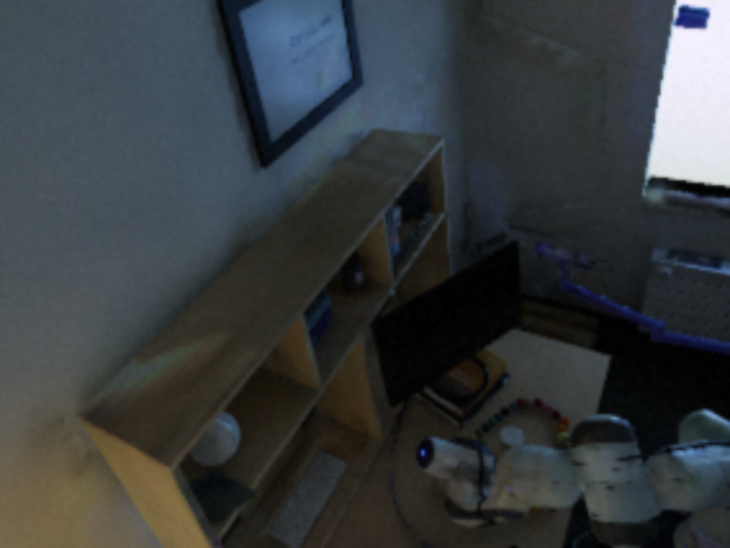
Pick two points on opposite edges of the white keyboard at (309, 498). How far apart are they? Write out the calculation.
Actual span ≈ 26.9 cm
Edge pixels: (282, 542), (335, 458)
Span in the image = sqrt((335 - 282)^2 + (542 - 458)^2) = 99 px
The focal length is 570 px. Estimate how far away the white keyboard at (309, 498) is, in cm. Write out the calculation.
Depth = focal length * actual span / span in the image = 570 * 26.9 / 99 = 154.9 cm
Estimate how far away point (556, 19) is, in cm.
228.8
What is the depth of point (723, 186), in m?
2.561
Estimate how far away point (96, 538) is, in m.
1.204
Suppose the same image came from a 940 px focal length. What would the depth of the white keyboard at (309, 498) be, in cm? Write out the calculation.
Depth = focal length * actual span / span in the image = 940 * 26.9 / 99 = 255.4 cm
